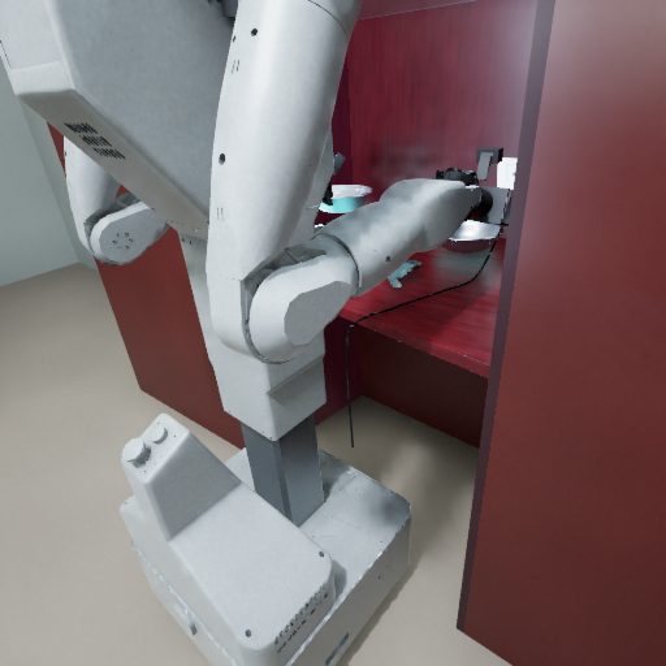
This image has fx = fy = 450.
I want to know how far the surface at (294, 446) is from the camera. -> about 94.6 centimeters
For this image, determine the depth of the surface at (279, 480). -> about 95.5 centimeters
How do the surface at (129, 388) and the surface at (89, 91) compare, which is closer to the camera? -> the surface at (89, 91)
